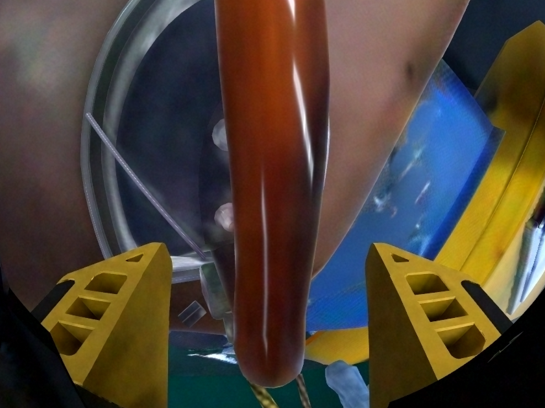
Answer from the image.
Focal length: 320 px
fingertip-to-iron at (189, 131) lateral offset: left: 32 mm
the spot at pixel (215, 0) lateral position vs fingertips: left: 13 mm
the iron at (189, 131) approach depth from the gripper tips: 43 mm
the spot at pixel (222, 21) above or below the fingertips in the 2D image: above
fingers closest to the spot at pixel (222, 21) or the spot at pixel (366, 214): the spot at pixel (222, 21)
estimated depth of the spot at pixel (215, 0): 73 mm
